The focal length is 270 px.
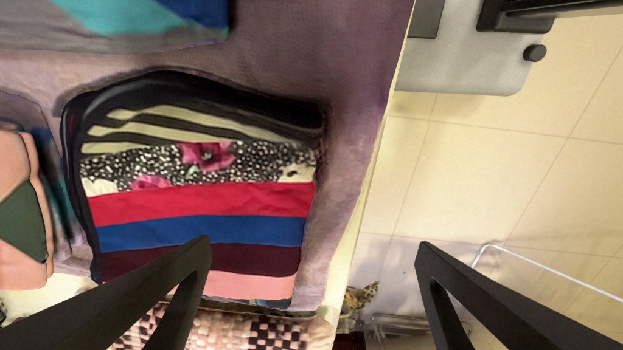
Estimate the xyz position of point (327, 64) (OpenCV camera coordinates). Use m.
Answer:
(0.013, -0.088, 0.212)

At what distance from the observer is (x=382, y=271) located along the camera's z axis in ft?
4.38

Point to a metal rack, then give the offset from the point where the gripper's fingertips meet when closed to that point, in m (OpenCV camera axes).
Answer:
[549,268], offset (0.922, 0.331, 0.919)

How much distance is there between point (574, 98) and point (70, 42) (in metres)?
1.33

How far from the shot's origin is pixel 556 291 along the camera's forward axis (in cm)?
138.2

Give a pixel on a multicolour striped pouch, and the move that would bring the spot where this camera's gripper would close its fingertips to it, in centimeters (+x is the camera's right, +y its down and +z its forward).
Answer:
(229, 175), offset (-7.6, -3.1, 12.7)

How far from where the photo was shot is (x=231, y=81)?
0.22 meters

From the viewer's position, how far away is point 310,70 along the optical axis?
0.21 meters

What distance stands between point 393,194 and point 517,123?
1.677 ft

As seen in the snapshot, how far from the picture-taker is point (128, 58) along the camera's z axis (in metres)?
0.21

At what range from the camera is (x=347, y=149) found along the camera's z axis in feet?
0.80

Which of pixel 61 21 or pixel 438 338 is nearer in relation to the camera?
pixel 438 338

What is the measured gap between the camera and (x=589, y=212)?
115.1cm

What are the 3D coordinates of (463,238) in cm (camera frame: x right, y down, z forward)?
(70.2, 29.3, 122.8)

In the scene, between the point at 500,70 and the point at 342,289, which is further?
the point at 500,70

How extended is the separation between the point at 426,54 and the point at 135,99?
2.285 ft

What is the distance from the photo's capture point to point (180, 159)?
237mm

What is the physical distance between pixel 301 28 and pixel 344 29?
0.105 ft

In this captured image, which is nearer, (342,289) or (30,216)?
(30,216)
